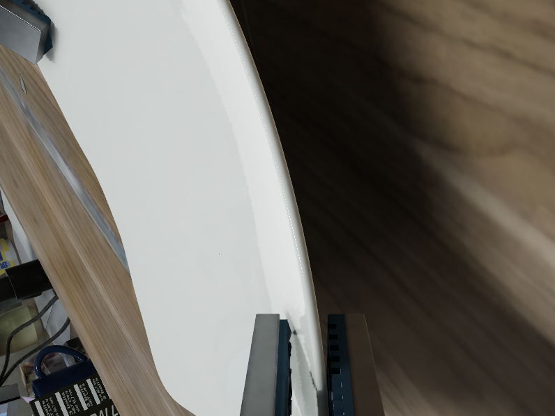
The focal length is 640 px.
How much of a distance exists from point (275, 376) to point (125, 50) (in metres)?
0.15

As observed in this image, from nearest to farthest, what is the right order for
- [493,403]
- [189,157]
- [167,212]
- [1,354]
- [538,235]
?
[538,235], [493,403], [189,157], [167,212], [1,354]

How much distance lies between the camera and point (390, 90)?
18.6 centimetres

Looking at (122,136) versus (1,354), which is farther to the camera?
(1,354)

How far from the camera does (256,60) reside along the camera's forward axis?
0.801 feet

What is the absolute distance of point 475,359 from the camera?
0.616ft

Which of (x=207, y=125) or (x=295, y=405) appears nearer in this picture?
(x=295, y=405)

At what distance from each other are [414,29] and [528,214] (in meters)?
0.06

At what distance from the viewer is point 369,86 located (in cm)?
19.3

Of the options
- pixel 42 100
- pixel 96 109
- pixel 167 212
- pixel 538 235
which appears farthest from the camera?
pixel 42 100

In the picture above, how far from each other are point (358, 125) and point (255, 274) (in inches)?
2.26

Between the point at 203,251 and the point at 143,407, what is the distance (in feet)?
1.27

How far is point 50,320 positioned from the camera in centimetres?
128.4

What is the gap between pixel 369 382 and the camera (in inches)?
5.31

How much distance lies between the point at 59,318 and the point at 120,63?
1015 mm

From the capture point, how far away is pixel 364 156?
0.672ft

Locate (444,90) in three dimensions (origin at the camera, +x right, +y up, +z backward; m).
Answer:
(0.044, 0.031, -0.168)

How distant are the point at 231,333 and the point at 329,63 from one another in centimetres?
10.4

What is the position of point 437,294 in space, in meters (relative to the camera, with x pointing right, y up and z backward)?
(0.049, -0.026, -0.194)

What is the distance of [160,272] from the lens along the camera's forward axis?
29.7 centimetres

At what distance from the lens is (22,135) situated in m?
0.69

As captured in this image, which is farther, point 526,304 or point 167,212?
point 167,212

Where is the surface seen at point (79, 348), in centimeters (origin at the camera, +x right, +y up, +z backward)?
(-32.4, -23.1, -106.2)
